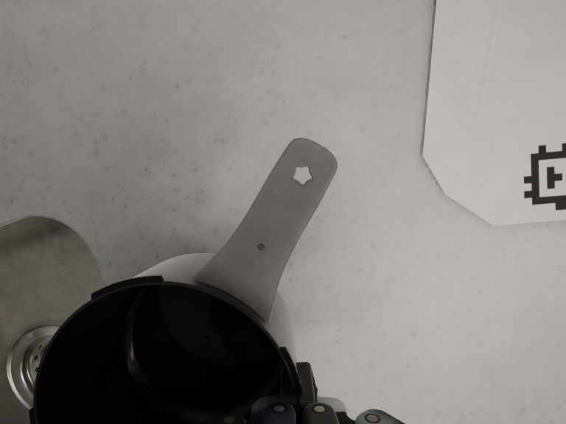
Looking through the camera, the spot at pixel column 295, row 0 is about 27 cm away.
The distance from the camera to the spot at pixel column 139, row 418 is 24 cm.
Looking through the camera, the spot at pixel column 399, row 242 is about 28 cm away.
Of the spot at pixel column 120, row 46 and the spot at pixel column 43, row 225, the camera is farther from the spot at pixel column 43, row 225.
